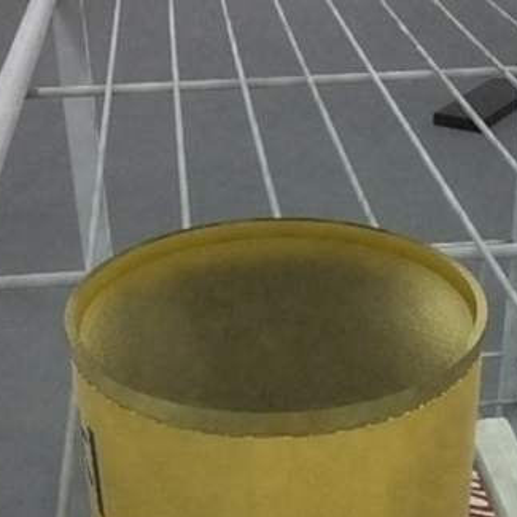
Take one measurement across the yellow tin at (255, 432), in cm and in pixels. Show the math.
Real size ≈ 5.6 cm
Endpoints: (81, 432), (475, 432)
Size in the image = 475 − 81 = 394 px
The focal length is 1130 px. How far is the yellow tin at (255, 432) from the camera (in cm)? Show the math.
Depth = focal length × real size / size in the image = 1130 × 5.6 / 394 = 16.1 cm
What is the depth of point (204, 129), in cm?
134.1
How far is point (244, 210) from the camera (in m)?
1.13
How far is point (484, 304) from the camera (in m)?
0.17
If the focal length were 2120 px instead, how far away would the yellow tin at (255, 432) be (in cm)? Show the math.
Depth = focal length × real size / size in the image = 2120 × 5.6 / 394 = 30.1 cm
